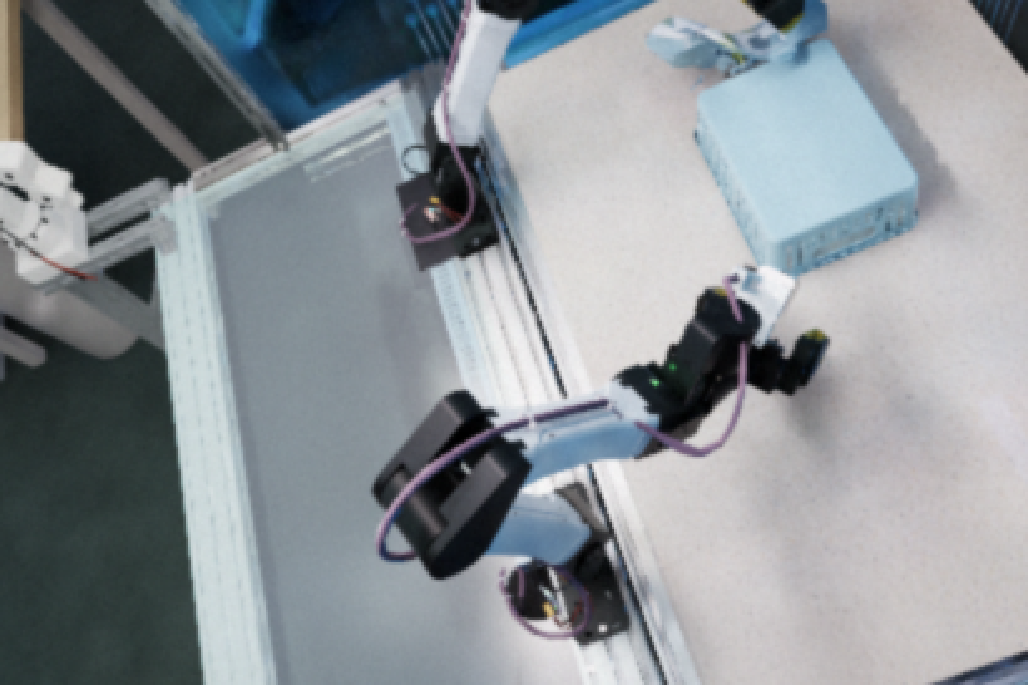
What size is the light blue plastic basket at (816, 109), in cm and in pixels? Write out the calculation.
Actual span ≈ 29.2 cm
Opposite edges: (759, 65), (853, 253)
Span in pixels = √((853 − 759)² + (253 − 65)²) = 210 px
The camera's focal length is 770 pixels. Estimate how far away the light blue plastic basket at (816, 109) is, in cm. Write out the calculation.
Distance from the camera = focal length × actual span / span in pixels = 770 × 29.2 / 210 = 107.1 cm
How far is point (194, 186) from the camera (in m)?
1.38
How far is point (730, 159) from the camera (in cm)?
101.2
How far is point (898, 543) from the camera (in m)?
0.88
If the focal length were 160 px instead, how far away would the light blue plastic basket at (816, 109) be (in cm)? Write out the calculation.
Distance from the camera = focal length × actual span / span in pixels = 160 × 29.2 / 210 = 22.2 cm
